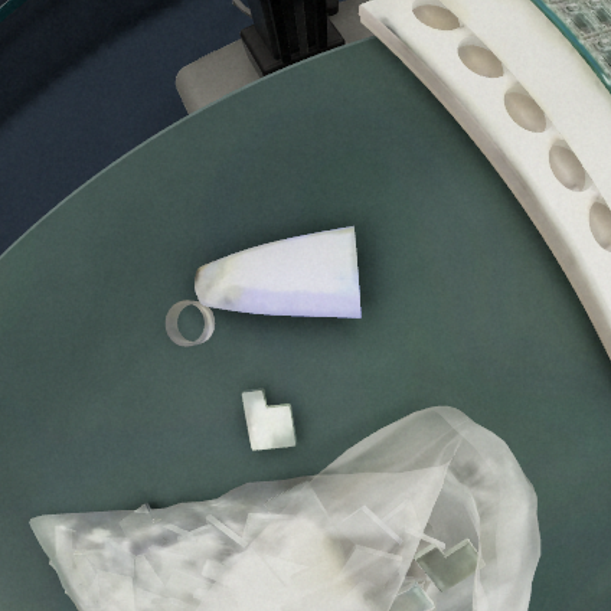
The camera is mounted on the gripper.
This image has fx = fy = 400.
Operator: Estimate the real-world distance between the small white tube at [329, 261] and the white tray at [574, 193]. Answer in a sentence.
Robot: The estimated distance from the white tray at [574, 193] to the small white tube at [329, 261] is 97 millimetres.
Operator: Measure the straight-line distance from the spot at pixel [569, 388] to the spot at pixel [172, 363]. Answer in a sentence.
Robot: The Euclidean distance from the spot at pixel [569, 388] to the spot at pixel [172, 363] measures 157 millimetres.
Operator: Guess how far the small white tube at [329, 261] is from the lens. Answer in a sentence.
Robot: Looking through the camera, the small white tube at [329, 261] is about 123 millimetres away.
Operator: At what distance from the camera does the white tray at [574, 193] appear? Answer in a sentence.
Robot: The scene depth at the white tray at [574, 193] is 123 millimetres.
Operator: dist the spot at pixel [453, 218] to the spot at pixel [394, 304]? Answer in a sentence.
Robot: The 3D distance between the spot at pixel [453, 218] and the spot at pixel [394, 304] comes to 40 millimetres.
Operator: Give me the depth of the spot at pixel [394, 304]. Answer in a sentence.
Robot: Looking through the camera, the spot at pixel [394, 304] is about 139 millimetres away.
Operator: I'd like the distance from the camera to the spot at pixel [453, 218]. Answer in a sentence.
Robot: The scene depth at the spot at pixel [453, 218] is 138 millimetres.
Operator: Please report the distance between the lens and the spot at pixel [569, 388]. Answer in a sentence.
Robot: The spot at pixel [569, 388] lies at roughly 133 millimetres from the camera.
